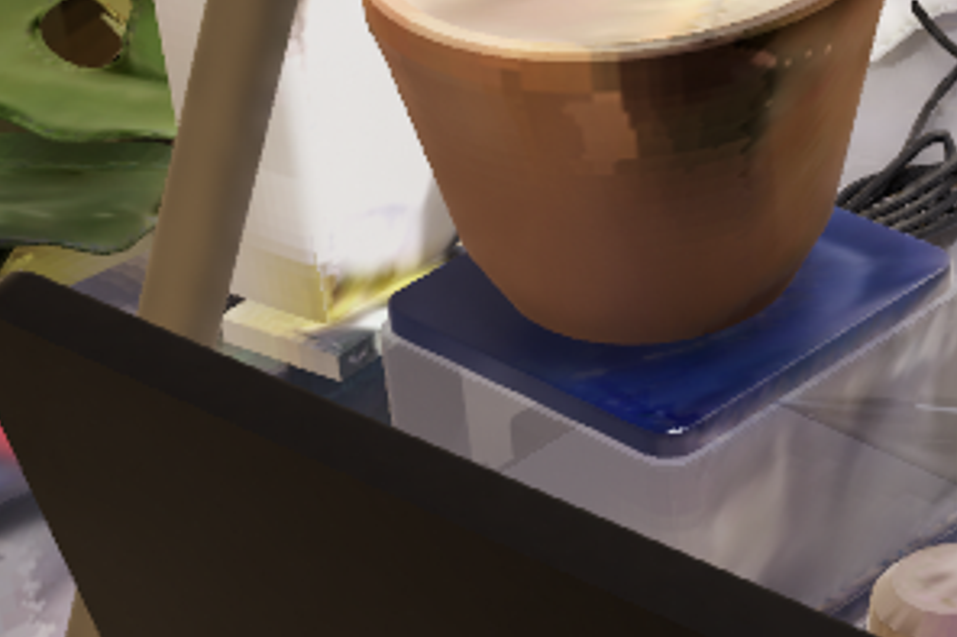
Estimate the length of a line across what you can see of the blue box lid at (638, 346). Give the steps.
Physical span ≈ 7.8 cm
Edge pixels: (464, 368), (917, 313)
Apparent span = √((917 - 464)² + (368 - 313)²) = 456 px
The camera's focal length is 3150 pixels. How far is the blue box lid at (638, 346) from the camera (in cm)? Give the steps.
Depth = focal length · physical span / apparent span = 3150 · 7.8 / 456 = 53.9 cm
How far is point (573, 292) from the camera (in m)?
0.52
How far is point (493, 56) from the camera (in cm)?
48.3
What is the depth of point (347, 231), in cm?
64.1
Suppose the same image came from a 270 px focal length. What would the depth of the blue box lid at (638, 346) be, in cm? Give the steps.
Depth = focal length · physical span / apparent span = 270 · 7.8 / 456 = 4.6 cm
